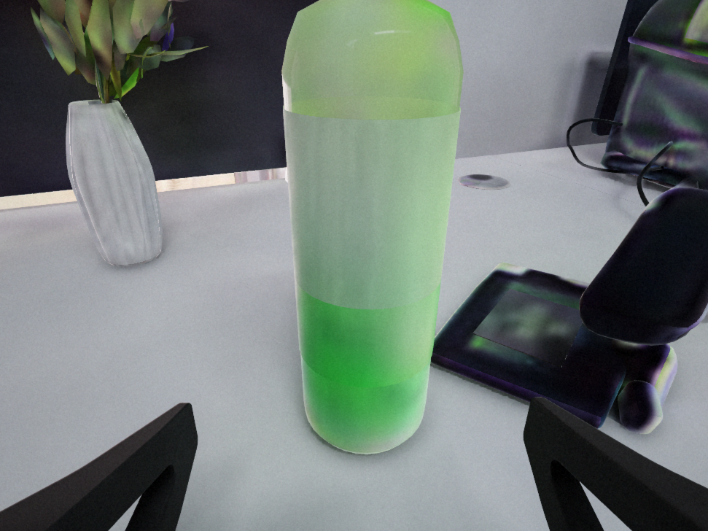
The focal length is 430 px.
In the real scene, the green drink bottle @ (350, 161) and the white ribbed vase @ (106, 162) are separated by 26.8 cm, point to point.
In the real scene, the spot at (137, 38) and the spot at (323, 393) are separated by 30.9 cm, point to point.
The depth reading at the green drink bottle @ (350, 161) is 13.2 cm.
